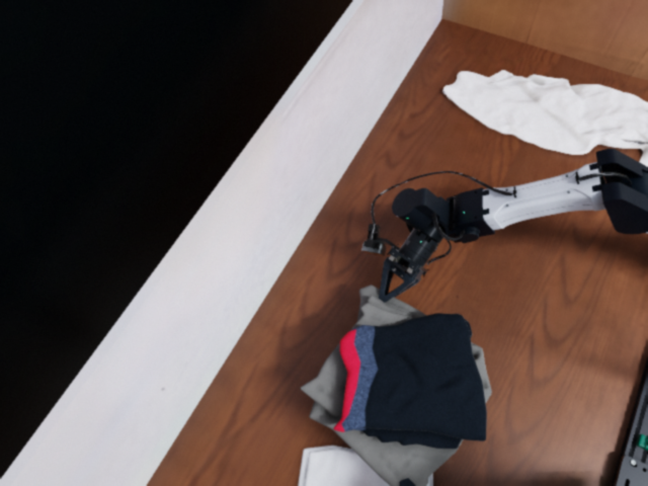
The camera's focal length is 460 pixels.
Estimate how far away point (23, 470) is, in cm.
58.5
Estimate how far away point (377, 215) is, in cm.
109.8
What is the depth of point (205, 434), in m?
0.92
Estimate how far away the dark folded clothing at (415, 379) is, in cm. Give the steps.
Real size ~ 22.3 cm
Edge pixels: (347, 375), (482, 383)
Size in the image = sqrt((482 - 347)**2 + (383 - 375)**2) = 135 px
Distance from the camera = focal length * real size / size in the image = 460 * 22.3 / 135 = 76.0 cm
